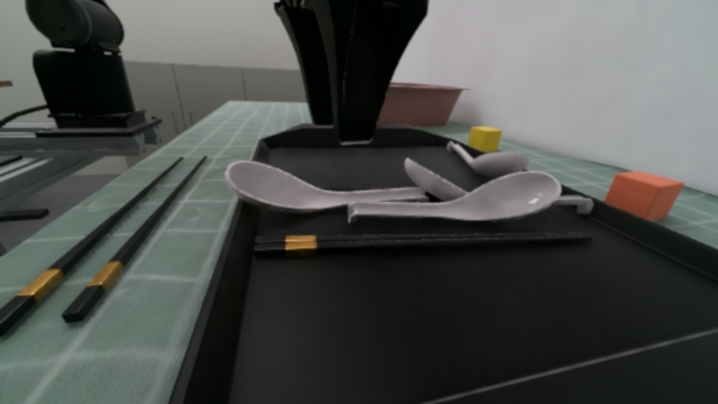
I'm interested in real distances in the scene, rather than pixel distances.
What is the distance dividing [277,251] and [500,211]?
0.560ft

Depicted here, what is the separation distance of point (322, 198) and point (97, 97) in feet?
1.337

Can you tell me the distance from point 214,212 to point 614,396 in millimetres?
231

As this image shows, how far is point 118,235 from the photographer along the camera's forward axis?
0.589ft

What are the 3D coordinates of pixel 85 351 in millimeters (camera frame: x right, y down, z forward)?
(-106, 58, 107)

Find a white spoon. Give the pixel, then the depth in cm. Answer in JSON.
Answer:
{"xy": [500, 204], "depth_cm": 22.2}

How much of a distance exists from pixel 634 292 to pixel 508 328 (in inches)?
3.42

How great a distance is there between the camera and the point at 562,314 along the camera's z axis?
5.26 inches

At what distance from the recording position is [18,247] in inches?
6.42

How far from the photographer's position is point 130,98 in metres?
0.430

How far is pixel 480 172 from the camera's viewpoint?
1.007 ft

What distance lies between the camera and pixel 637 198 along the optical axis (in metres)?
0.233

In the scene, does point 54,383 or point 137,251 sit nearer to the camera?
point 54,383

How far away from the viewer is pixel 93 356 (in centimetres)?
10.6

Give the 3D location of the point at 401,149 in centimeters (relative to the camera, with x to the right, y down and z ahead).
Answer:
(6.3, -7.8, 41.2)

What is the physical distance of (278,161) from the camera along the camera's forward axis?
1.093ft

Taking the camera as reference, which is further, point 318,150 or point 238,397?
point 318,150

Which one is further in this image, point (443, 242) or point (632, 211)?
point (632, 211)
